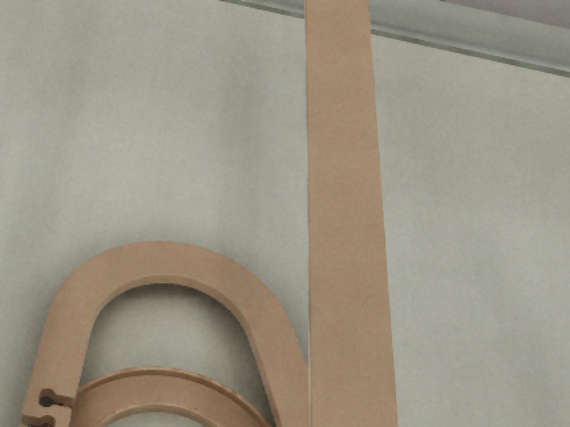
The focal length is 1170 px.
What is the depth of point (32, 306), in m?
0.357
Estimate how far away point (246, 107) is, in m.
0.426
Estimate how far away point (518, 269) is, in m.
0.404
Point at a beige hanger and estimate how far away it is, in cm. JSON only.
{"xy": [336, 244], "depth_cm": 20.2}
